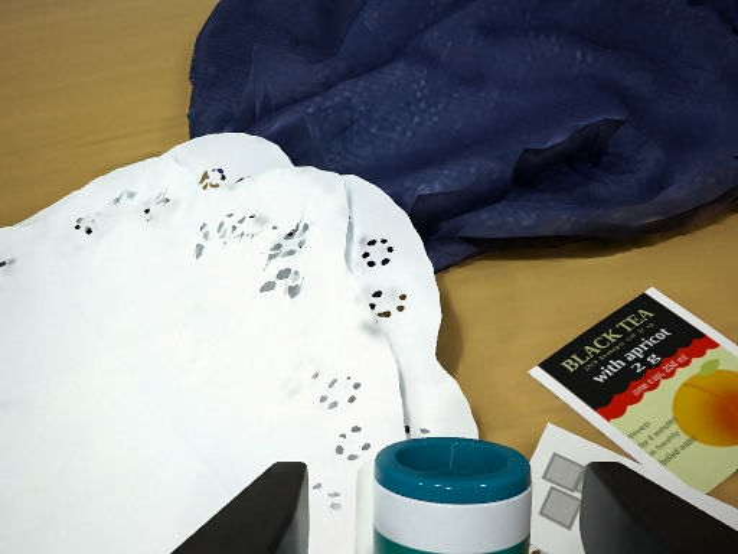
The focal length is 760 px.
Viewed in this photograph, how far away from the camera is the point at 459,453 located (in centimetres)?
10.0

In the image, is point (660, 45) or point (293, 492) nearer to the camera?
point (293, 492)

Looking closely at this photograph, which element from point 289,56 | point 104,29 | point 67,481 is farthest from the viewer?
point 104,29

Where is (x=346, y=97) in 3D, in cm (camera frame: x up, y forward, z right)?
(6.8, 28.8, -0.8)

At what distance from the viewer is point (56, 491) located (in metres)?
0.224

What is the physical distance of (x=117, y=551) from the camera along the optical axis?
207mm

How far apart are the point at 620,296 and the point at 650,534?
0.202 metres

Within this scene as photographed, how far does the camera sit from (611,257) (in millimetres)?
282

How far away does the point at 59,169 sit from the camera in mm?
369

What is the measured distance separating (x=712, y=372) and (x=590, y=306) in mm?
46

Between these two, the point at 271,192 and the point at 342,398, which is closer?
the point at 342,398

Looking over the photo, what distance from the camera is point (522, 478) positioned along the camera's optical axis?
0.087 metres

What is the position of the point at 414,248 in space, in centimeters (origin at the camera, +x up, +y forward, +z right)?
(0.9, 23.8, 1.4)

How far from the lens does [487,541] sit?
8.4cm

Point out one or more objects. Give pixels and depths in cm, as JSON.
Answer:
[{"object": "tea packet", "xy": [676, 380], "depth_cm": 23.4}]

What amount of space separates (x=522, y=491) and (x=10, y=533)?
0.181m

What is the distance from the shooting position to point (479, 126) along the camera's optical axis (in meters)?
0.290

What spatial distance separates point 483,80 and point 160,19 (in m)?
0.276
